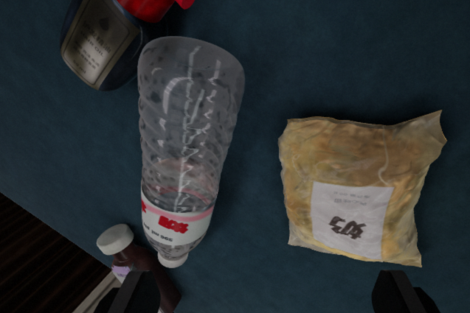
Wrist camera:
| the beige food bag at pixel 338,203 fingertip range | 7.0 centimetres. |
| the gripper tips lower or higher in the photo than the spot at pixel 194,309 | Higher. |
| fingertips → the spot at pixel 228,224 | 17.6 centimetres. |
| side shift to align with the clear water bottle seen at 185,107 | 4.1 centimetres to the left. |
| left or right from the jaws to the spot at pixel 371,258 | Right. |
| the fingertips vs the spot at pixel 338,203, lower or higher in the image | Lower. |
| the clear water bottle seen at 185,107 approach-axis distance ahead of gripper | 6.2 centimetres. |
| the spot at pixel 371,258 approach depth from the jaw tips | 4.7 centimetres. |
